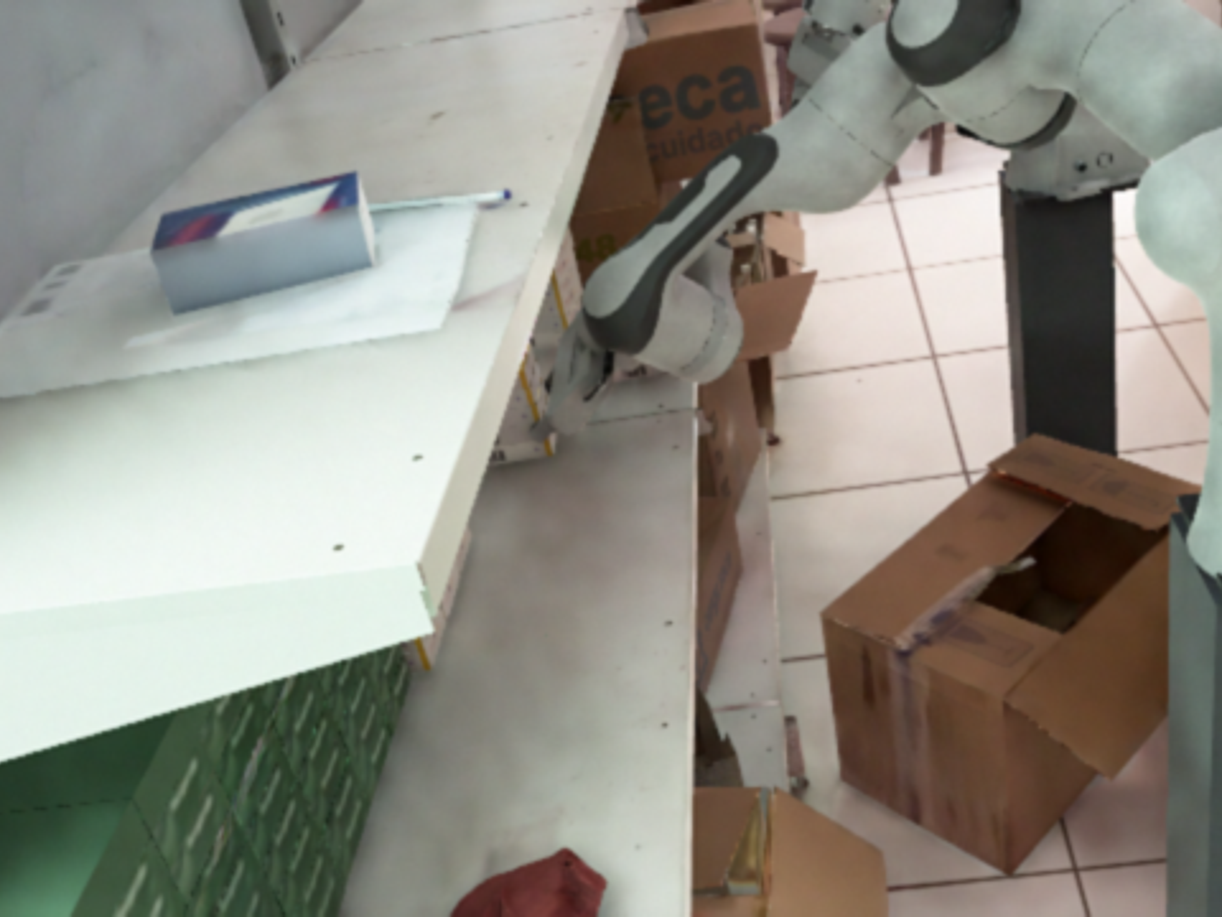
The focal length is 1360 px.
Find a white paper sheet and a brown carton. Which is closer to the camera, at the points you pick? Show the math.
White paper sheet: pixel (49, 332), depth ~ 81.0 cm
Brown carton: pixel (1009, 750), depth ~ 159.3 cm
Comparison: 81.0 < 159.3
Closer to the camera: white paper sheet
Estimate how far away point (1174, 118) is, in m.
1.061
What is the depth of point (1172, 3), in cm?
108.5
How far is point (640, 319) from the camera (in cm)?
130.0
